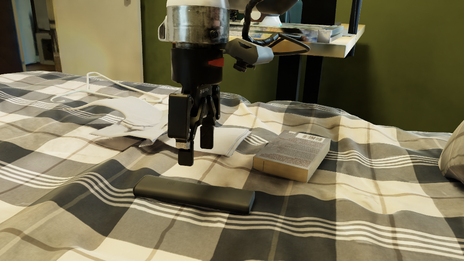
Question: how far the dark elongated box near (x=205, y=191) from the crumpled cloth near (x=144, y=119)
Use cm.
Answer: 30.0 centimeters

Question: Which is the far one, the dark elongated box near (x=205, y=191) or the grey paperback?
Answer: the grey paperback

Question: nearer the camera? the white clothes hanger or the crumpled cloth near (x=144, y=119)
Answer: the crumpled cloth

